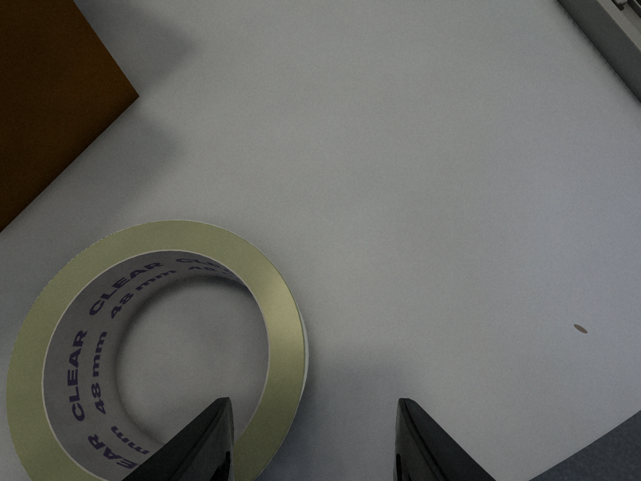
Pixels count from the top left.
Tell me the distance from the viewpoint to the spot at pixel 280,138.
Around 20.3 centimetres.
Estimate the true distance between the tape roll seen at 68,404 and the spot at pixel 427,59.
Around 24.9 centimetres.
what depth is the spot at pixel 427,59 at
Around 22.0 centimetres.
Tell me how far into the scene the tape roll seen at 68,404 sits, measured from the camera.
Around 12.9 centimetres.
